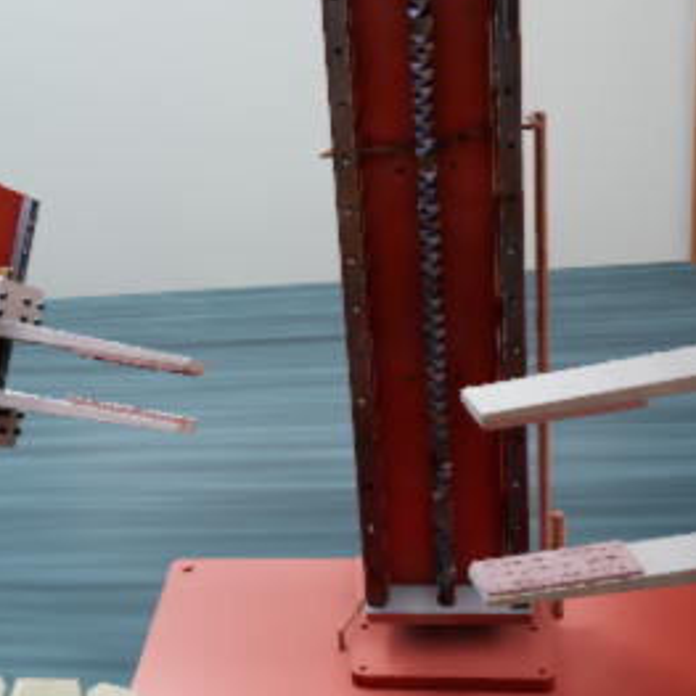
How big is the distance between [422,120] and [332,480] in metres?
1.13

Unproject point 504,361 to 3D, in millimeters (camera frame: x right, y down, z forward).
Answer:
(120, 10, 896)

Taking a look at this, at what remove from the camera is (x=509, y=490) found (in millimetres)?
932

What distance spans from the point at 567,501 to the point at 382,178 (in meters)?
1.03

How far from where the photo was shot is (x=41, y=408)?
46.2cm

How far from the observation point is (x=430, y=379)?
35.66 inches

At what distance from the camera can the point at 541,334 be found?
3.163 feet

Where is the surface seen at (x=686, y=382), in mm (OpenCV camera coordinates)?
(106, 11, 371)

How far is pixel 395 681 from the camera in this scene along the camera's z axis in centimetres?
96.0

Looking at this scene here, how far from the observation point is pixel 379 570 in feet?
3.17

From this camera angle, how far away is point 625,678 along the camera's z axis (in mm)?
974

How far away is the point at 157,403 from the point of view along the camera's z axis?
87.45 inches

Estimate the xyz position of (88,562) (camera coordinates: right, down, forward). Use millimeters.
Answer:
(-406, 336, 1666)

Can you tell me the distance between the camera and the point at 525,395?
1.208ft
